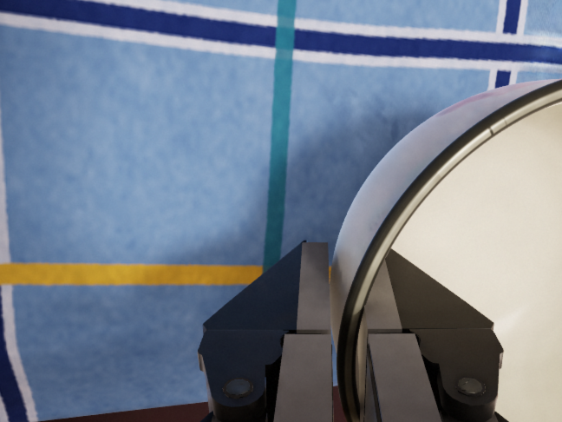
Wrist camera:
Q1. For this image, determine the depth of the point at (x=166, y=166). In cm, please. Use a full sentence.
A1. Along the camera's viewing axis, the point at (x=166, y=166) is 16 cm out.

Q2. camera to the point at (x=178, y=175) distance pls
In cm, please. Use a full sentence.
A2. The point at (x=178, y=175) is at a depth of 16 cm.

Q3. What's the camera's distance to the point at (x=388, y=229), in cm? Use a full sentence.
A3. The point at (x=388, y=229) sits 10 cm from the camera.

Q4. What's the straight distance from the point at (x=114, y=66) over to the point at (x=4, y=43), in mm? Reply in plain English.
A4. Straight-line distance, the point at (x=114, y=66) to the point at (x=4, y=43): 26 mm.

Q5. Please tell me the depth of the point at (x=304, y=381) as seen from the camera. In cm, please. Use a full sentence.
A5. The point at (x=304, y=381) sits 8 cm from the camera.

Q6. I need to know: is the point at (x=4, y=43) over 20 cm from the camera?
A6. No.

